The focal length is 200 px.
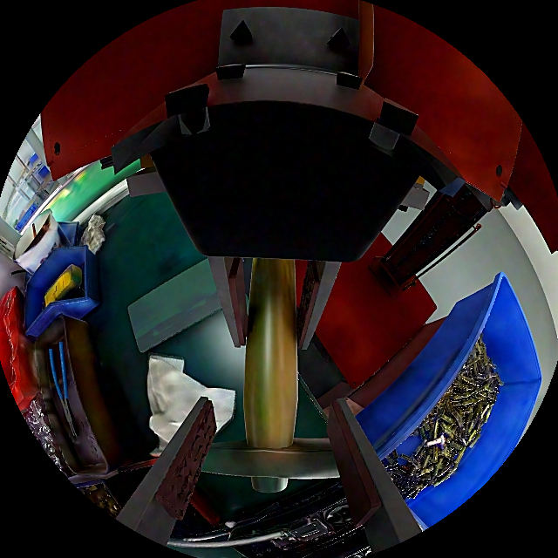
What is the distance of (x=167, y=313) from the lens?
0.244 metres

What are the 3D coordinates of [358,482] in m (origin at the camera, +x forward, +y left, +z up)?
(0.033, -0.023, -0.059)

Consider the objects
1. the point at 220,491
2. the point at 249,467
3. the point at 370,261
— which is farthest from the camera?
the point at 370,261

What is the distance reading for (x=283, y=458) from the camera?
77mm

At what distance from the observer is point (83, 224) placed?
318 millimetres

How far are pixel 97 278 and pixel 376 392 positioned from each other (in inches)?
30.34

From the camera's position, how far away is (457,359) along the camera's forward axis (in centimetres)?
24.9

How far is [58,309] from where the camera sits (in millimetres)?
184

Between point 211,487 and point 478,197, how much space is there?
72.4cm

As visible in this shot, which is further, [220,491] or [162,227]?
[162,227]

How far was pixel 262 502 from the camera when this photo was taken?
0.478 ft

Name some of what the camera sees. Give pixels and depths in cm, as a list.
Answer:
- wooden handled hammer [254, 455]: 7.9 cm
- brown tray [103, 420]: 15.2 cm
- black housing [330, 499]: 11.8 cm

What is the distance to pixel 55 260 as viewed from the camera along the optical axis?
21.3 centimetres

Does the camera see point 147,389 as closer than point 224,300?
No

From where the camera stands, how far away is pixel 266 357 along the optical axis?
10.1 cm

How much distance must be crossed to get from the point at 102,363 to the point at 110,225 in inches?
11.32

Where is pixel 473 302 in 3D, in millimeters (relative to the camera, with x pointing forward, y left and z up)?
(379, -560, -66)

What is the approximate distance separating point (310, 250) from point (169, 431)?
0.274m
